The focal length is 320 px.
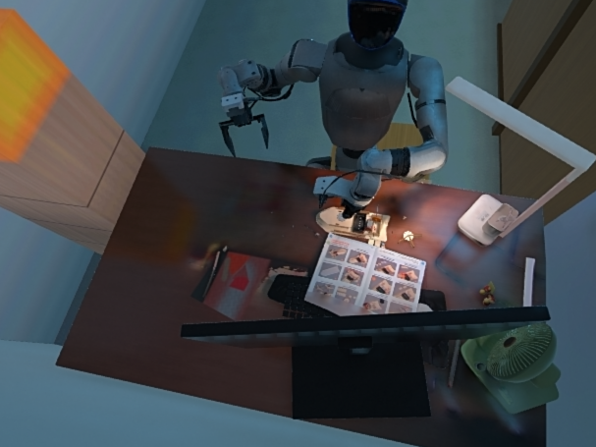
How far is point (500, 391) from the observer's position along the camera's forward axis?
2.320 ft

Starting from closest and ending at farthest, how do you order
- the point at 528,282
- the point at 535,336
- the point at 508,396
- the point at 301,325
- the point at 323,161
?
the point at 301,325
the point at 535,336
the point at 508,396
the point at 528,282
the point at 323,161

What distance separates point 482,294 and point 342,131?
569mm

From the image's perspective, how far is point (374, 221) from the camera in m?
0.933

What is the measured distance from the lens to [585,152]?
582 mm

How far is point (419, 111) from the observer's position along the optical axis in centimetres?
73.7

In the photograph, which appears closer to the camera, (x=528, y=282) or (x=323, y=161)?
(x=528, y=282)

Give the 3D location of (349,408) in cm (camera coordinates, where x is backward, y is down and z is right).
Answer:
(-71.4, 43.1, 11.9)

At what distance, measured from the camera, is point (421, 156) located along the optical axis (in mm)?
702

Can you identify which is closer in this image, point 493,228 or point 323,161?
point 493,228

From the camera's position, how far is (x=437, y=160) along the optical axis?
0.705 m

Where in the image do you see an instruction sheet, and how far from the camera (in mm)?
[364, 280], 837 mm

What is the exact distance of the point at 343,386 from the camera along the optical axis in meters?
0.736

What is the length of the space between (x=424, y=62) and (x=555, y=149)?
324 mm

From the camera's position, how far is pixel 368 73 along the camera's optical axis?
28.95 inches

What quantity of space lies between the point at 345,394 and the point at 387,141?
1.060 meters

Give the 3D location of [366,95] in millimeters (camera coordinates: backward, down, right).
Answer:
(-769, -299, 163)

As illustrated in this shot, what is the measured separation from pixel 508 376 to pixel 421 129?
565mm

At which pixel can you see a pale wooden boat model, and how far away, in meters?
(375, 224), 0.928 meters
